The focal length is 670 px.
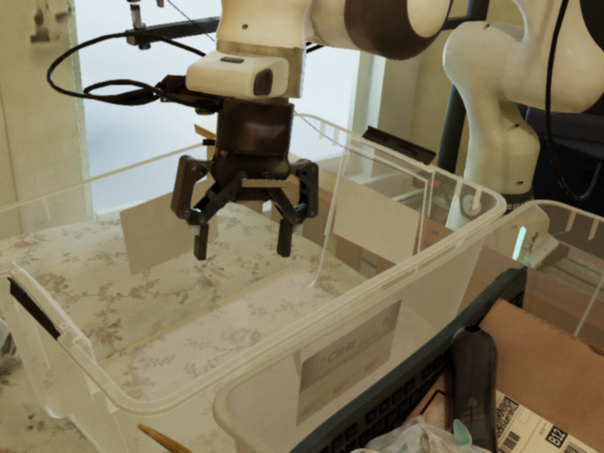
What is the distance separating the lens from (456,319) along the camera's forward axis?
761mm

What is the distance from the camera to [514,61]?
38.63 inches

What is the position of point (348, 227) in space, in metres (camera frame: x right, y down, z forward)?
(0.071, 0.002, 1.024)

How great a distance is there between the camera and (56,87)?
0.663 meters

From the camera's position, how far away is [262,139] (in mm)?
635

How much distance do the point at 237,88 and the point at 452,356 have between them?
366 mm

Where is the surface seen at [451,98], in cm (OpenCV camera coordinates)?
(31.9, -27.3, 143.8)

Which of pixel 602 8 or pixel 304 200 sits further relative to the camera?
pixel 602 8

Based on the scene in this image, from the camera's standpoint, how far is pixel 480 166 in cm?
107.4

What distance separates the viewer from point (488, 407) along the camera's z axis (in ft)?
2.210

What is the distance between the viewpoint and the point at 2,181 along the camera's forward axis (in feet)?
4.201

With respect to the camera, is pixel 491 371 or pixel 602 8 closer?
pixel 491 371

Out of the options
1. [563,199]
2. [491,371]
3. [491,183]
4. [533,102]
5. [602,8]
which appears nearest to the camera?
[491,371]

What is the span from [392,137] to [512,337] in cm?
34.6

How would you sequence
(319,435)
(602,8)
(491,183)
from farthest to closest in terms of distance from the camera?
1. (602,8)
2. (491,183)
3. (319,435)

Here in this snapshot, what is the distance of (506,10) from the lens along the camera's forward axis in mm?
2011

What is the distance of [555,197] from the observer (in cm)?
133.5

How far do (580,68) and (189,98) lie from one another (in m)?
0.558

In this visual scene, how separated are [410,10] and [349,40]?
7.4 cm

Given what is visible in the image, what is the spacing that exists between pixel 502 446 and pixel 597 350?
14.6 centimetres

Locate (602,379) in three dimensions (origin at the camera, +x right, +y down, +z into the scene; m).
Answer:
(0.307, 0.156, 0.687)

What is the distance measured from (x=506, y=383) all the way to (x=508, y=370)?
1.6 centimetres

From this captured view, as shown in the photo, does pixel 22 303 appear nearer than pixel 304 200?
Yes
